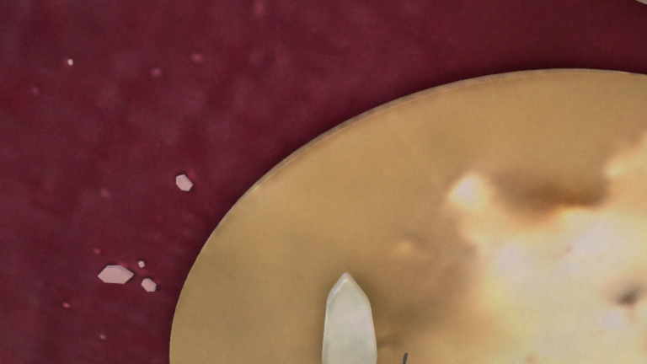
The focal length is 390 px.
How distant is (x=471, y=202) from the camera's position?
9.5 centimetres

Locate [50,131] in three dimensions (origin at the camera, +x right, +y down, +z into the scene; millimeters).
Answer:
(-68, -12, 97)

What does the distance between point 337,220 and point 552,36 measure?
63 mm

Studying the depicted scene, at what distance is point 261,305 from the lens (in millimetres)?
111

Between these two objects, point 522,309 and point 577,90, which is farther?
point 522,309

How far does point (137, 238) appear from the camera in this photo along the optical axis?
0.110 meters

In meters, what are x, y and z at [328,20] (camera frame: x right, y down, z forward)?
(0.001, -0.035, 0.084)

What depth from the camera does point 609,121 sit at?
3.35 inches

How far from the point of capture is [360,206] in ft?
0.316

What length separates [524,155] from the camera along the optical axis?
0.089 meters

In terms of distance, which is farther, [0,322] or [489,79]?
[0,322]

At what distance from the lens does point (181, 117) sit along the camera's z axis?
9.4 cm

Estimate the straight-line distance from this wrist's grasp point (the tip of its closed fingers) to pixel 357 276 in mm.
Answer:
27

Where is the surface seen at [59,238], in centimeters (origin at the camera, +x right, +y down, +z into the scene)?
(-7.4, 1.6, 11.1)

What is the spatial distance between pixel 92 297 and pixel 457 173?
112 millimetres

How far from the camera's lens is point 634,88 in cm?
8.2

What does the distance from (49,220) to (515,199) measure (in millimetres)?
123

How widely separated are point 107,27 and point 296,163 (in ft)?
0.168

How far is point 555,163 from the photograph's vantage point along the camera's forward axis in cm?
9.0

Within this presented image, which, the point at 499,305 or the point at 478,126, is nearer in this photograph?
the point at 478,126

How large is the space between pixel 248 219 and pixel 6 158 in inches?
2.53

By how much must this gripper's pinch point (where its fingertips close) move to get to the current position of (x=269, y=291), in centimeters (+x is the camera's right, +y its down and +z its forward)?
(-1.9, -2.1, 1.2)

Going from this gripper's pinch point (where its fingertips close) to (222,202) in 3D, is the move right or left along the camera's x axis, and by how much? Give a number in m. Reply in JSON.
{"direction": "left", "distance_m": 0.031}

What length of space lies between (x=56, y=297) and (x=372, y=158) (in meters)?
0.106
